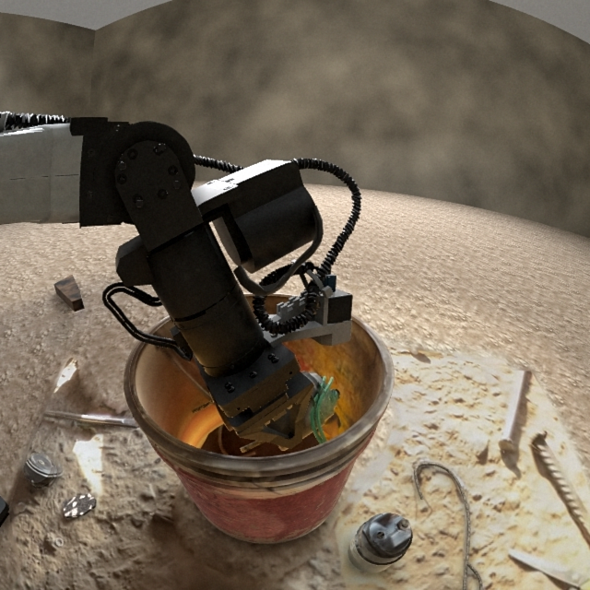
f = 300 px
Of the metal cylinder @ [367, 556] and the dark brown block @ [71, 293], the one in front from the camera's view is the metal cylinder.
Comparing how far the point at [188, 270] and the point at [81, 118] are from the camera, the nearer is the point at [81, 118].
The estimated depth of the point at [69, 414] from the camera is 38.7cm.
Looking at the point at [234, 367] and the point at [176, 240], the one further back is the point at [234, 367].
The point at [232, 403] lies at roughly 19.3cm from the camera.
